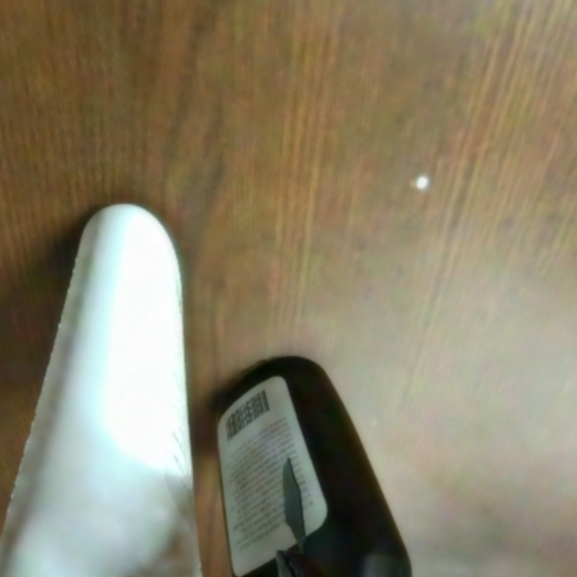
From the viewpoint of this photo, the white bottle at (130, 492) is 2.7 in away.
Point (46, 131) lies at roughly 4.3 in from the camera.
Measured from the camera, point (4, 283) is 5.4 in away.
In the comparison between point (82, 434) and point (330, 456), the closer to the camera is point (82, 434).
